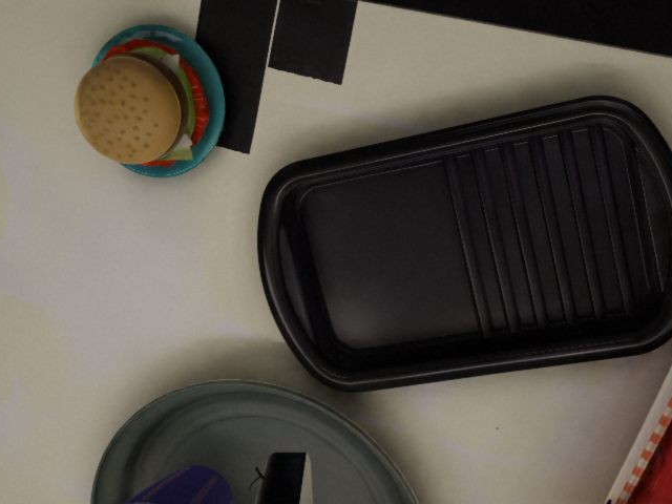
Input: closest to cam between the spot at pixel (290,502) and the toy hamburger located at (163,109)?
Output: The spot at pixel (290,502).
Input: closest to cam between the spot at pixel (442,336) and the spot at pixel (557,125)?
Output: The spot at pixel (557,125).
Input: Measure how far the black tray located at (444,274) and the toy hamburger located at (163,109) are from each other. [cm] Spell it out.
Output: Twenty centimetres.
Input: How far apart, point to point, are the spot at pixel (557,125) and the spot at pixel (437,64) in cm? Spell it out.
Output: Eight centimetres.
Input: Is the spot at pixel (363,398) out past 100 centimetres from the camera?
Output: No.
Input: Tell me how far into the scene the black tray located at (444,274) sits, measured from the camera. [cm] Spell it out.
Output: Fifty-eight centimetres.
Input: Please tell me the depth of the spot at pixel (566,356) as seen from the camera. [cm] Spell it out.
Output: Fifty-five centimetres.
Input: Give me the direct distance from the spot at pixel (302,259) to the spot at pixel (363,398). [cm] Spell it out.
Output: Eleven centimetres.
